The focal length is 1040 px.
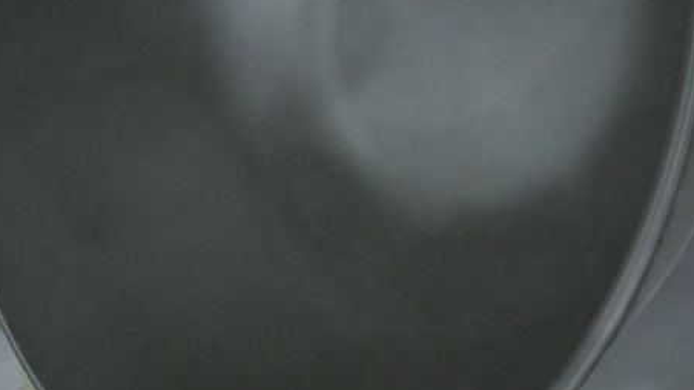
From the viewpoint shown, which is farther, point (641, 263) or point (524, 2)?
point (524, 2)

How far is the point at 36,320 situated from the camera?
26.4 centimetres

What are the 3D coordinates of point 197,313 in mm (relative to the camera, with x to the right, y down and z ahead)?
(-40, 32, 281)

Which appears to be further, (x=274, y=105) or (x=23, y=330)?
(x=274, y=105)

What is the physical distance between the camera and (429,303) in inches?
10.59

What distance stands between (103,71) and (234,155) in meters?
0.04

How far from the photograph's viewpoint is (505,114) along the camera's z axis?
262mm

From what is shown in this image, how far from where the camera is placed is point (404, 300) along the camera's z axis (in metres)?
0.27

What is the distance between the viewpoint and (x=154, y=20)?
308mm

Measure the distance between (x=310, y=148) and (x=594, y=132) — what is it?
90mm

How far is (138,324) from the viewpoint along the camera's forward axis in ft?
0.90

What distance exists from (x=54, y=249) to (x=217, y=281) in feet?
0.15

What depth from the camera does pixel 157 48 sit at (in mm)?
309

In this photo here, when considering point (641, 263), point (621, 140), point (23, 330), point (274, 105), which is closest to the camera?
point (641, 263)

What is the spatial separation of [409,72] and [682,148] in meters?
0.15

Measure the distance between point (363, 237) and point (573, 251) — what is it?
0.07 m

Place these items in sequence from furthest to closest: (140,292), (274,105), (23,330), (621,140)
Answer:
(274,105)
(140,292)
(23,330)
(621,140)

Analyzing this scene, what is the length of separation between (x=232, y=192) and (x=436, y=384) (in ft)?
0.31

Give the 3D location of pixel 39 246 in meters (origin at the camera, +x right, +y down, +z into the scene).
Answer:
(-0.083, 0.014, 0.277)

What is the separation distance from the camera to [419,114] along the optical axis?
28.1 cm

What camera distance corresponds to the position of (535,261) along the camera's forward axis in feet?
0.82

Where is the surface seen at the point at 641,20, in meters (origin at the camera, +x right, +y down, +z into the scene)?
(0.066, -0.039, 0.235)

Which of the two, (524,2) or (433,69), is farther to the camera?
(433,69)
